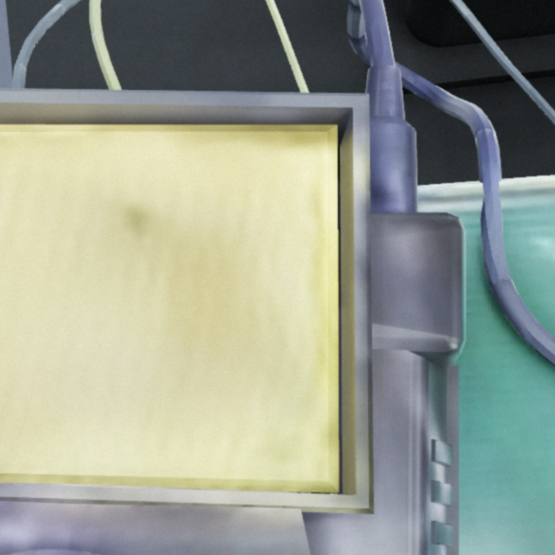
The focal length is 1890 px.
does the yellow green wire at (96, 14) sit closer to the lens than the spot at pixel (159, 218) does no
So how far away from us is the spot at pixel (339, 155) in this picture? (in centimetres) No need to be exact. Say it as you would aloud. thirty centimetres
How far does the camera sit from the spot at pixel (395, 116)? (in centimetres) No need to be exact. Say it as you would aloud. thirty-five centimetres
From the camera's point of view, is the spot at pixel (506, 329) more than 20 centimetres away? yes
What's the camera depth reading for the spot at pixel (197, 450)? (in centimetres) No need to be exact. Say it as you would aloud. twenty-eight centimetres
